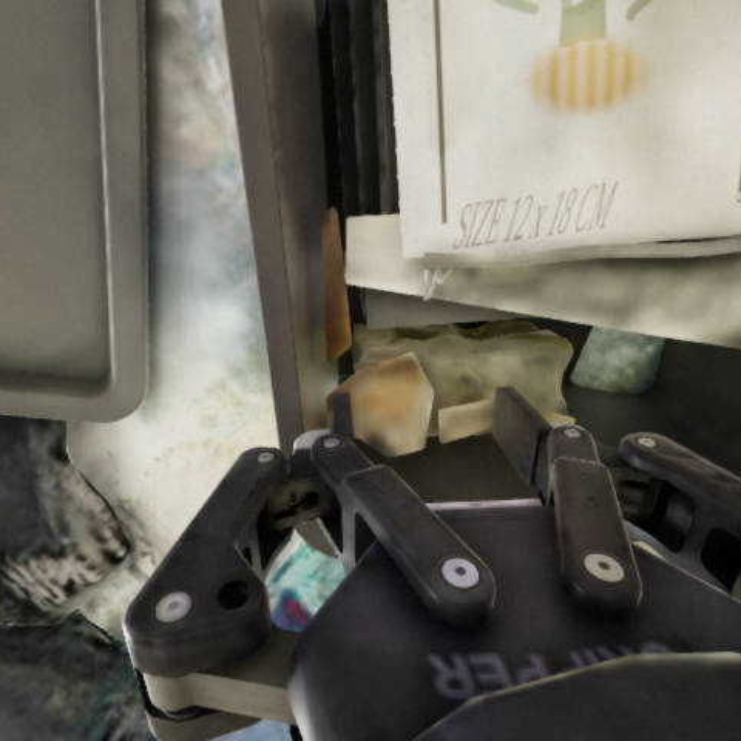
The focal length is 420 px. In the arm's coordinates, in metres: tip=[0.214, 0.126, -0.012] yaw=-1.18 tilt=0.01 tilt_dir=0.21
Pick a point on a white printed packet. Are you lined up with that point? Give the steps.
White printed packet: pixel (650, 145)
Spot straight below the gripper: (412, 390)
Offset right in the image: about 0.081 m
Offset up in the image: about 0.096 m
Image right, in the arm's axes = (cos(yaw), sin(yaw)) = (cos(-1.18), sin(-1.18)) = (0.381, -0.925)
Image up, in the arm's axes = (-sin(yaw), cos(yaw)) = (0.925, 0.381)
Move = offset right * image right + offset up * image up = 0.081 * (0.381, -0.925) + 0.096 * (0.925, 0.381) = (0.120, -0.038) m
New position = tip + move = (0.214, 0.126) + (0.120, -0.038) = (0.334, 0.088) m
Length of the move = sqrt(0.120^2 + (-0.038)^2) = 0.126 m
Lined up (within 0.02 m)? 0.126 >= 0.02, so no
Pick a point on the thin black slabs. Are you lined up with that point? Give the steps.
Thin black slabs: pixel (358, 28)
Spot straight below the gripper: (412, 390)
Offset right in the image: about -0.021 m
Offset up in the image: about 0.144 m
Image right, in the arm's axes = (cos(yaw), sin(yaw)) = (cos(-1.18), sin(-1.18)) = (0.381, -0.925)
Image up, in the arm's axes = (-sin(yaw), cos(yaw)) = (0.925, 0.381)
Move = offset right * image right + offset up * image up = -0.021 * (0.381, -0.925) + 0.144 * (0.925, 0.381) = (0.125, 0.074) m
New position = tip + move = (0.214, 0.126) + (0.125, 0.074) = (0.339, 0.200) m
Length of the move = sqrt(0.125^2 + 0.074^2) = 0.145 m
Lined up (within 0.02 m)? 0.145 >= 0.02, so no
